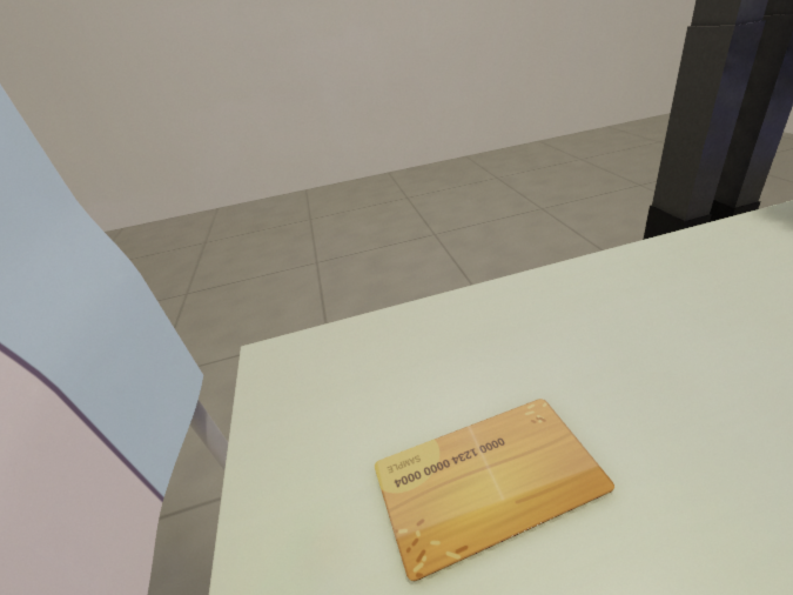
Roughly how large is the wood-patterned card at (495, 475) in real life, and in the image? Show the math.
Real size: about 8.7 cm
Edge pixels: (391, 523), (577, 438)
Size in the image = sqrt((577 - 391)^2 + (523 - 438)^2) = 205 px
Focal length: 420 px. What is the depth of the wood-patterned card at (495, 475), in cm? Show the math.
Distance from the camera = focal length * real size / size in the image = 420 * 8.7 / 205 = 17.8 cm
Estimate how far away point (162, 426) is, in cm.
35.0
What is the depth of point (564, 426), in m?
0.190
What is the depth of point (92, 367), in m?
0.287
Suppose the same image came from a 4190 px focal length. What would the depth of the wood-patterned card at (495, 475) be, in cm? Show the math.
Distance from the camera = focal length * real size / size in the image = 4190 * 8.7 / 205 = 177.8 cm
